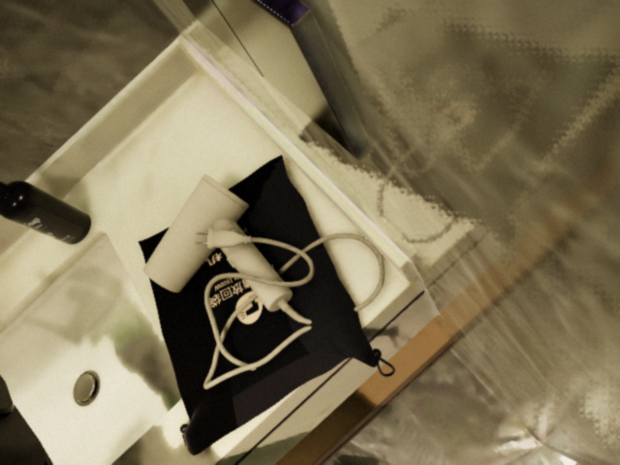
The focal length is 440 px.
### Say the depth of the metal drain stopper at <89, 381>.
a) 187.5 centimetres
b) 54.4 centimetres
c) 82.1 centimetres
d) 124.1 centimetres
c

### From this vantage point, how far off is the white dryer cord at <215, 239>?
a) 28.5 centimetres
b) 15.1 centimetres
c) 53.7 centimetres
c

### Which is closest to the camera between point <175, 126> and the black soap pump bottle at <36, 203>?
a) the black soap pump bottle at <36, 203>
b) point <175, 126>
a

